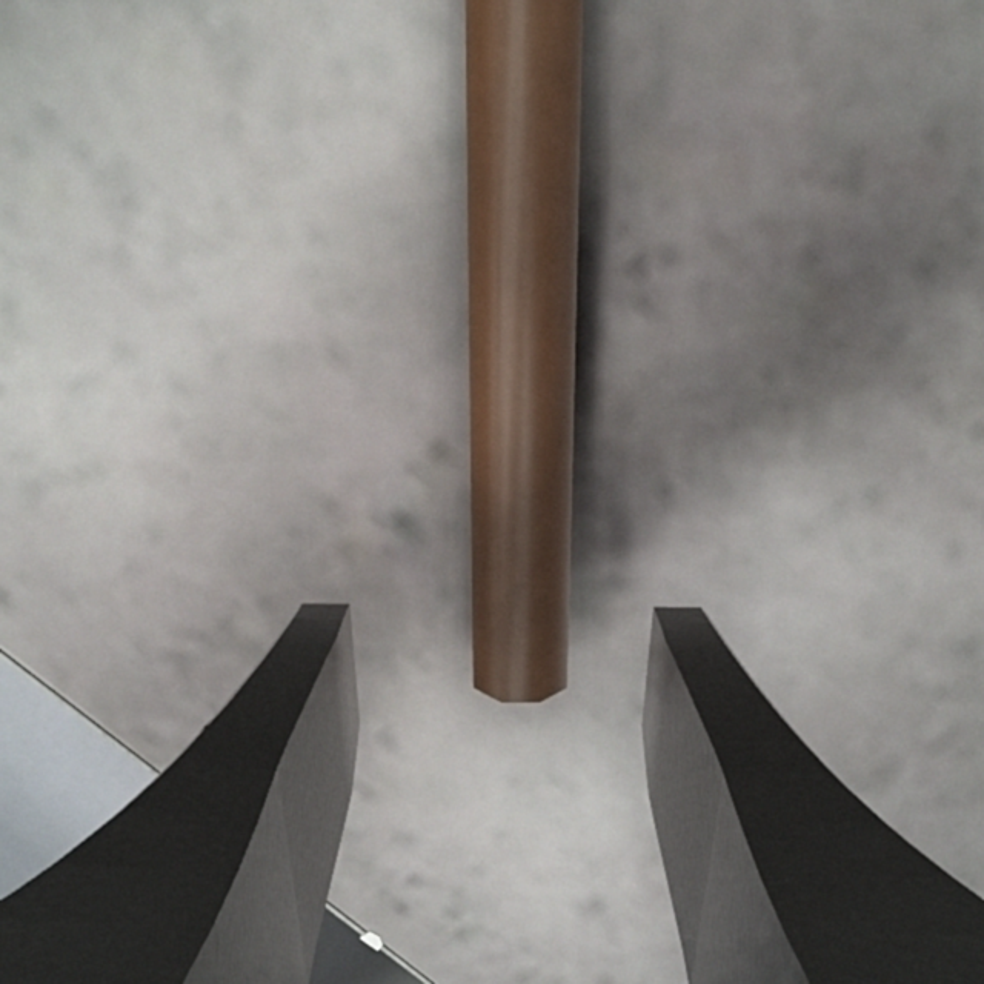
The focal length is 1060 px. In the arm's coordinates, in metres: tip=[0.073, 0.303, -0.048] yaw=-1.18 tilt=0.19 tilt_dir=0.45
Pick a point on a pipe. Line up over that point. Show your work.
Pipe: pixel (541, 234)
Where the gripper would land: (500, 625)
Error right in the picture ~ 0.005 m
Error up in the picture ~ 0.054 m
Picture right, in the arm's axes = (cos(yaw), sin(yaw)) = (cos(-1.18), sin(-1.18)) = (0.381, -0.925)
Picture up, in the arm's axes = (-sin(yaw), cos(yaw)) = (0.925, 0.381)
Move = error right * picture right + error up * picture up = 0.005 * (0.381, -0.925) + 0.054 * (0.925, 0.381) = (0.052, 0.016) m
Target = tip + move = (0.073, 0.303) + (0.052, 0.016) = (0.125, 0.319) m
Distance to move = sqrt(0.052**2 + 0.016**2) = 0.054 m
Lined up before the move (within 0.02 m)? 0.054 >= 0.02, so no
